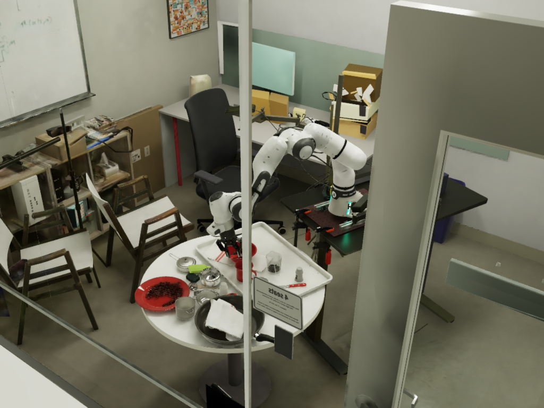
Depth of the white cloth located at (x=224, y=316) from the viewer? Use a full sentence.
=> The range from the camera to the white cloth located at (x=224, y=316) is 2.60 metres.
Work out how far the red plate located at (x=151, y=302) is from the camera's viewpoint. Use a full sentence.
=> The red plate located at (x=151, y=302) has a depth from the camera of 2.80 metres.
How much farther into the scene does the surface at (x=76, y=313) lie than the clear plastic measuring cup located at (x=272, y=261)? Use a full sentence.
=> With the clear plastic measuring cup located at (x=272, y=261) set to zero depth, the surface at (x=76, y=313) sits at 0.86 metres.
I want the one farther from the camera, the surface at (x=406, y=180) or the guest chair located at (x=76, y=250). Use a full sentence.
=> Of the surface at (x=406, y=180) and the guest chair located at (x=76, y=250), the one with the larger depth is the guest chair located at (x=76, y=250).
